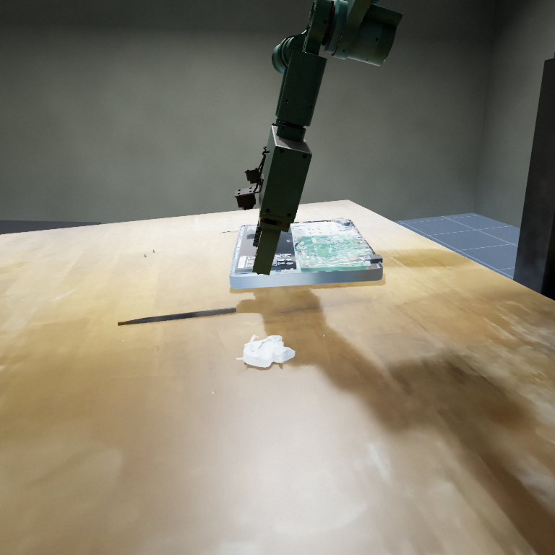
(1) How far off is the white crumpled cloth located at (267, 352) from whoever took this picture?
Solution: 42.3 cm
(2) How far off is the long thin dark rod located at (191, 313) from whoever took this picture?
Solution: 52.3 cm
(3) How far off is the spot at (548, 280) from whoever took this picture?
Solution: 61.6 cm
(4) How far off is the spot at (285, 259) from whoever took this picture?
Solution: 64.2 cm
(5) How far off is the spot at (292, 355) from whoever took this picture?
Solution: 42.5 cm
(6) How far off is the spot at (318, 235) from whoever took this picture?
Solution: 77.6 cm
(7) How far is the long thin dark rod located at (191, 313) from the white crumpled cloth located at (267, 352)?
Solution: 14.1 cm
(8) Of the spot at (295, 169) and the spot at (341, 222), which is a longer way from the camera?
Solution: The spot at (341, 222)
